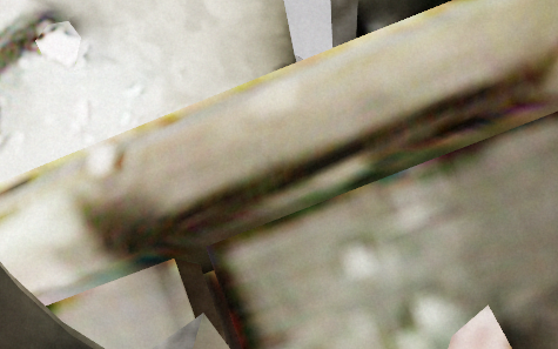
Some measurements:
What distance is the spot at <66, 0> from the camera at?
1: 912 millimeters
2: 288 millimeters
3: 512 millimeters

1

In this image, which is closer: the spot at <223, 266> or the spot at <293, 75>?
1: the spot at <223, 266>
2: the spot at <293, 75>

1

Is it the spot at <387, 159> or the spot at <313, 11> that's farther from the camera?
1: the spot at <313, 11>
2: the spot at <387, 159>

1

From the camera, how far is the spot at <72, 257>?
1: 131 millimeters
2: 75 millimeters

1

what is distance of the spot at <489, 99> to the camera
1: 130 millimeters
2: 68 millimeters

1

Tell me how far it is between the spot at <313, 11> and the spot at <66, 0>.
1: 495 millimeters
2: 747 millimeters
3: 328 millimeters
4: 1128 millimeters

3

